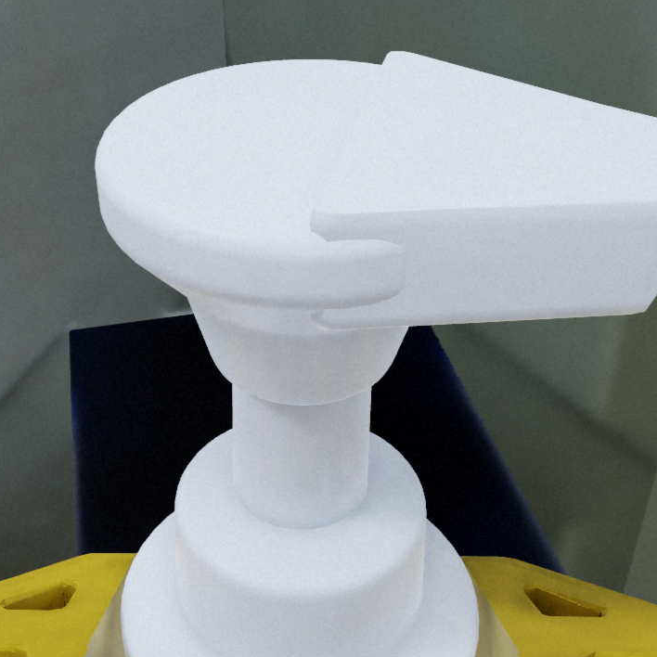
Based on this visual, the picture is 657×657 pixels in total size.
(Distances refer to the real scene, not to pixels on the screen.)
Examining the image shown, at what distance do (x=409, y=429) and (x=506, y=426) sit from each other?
79mm

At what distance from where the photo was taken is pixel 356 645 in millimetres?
72

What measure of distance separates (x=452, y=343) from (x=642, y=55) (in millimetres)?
107

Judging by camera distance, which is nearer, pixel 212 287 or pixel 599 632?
pixel 212 287

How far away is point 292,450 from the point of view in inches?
2.61

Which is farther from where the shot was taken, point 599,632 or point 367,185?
point 599,632

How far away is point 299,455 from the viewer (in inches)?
2.62

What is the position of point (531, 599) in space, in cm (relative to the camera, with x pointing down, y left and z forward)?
(2.3, -1.7, 8.6)

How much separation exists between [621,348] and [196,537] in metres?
0.10

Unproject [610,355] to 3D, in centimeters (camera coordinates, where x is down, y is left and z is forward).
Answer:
(0.4, -4.4, 16.2)

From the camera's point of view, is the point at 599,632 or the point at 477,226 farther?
the point at 599,632

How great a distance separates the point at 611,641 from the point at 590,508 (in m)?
0.10

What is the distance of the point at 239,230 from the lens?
0.05 m

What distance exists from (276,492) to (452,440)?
0.18m

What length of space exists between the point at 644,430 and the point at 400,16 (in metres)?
0.13

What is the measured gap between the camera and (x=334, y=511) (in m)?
0.07

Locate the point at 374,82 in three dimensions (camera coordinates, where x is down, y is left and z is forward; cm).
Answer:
(-1.5, -0.3, 6.2)

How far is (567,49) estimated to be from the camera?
164 mm

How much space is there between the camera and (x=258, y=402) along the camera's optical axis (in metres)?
0.07

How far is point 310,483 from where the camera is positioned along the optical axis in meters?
0.07

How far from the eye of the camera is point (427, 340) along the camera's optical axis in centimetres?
26.0
